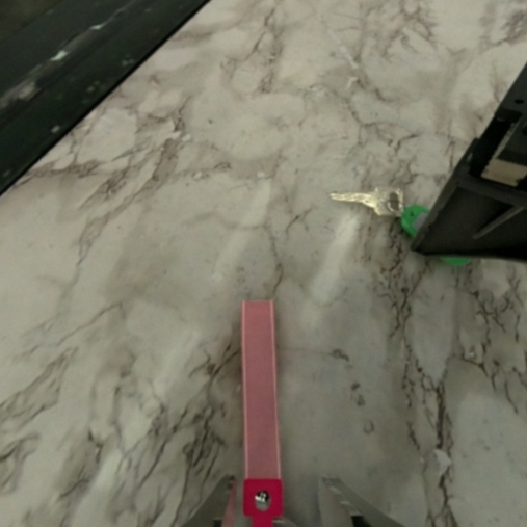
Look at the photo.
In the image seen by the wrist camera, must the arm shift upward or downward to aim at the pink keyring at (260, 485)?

down

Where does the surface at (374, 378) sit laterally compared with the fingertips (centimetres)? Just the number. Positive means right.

5.3

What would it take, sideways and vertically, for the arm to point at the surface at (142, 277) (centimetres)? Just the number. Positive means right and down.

[-8.2, -6.1]

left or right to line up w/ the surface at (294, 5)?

right

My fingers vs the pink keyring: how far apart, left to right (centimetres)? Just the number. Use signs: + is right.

-0.9

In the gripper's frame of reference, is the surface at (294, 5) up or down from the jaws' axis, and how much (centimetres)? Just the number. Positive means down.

-30.9

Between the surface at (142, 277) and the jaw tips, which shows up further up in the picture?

the surface at (142, 277)

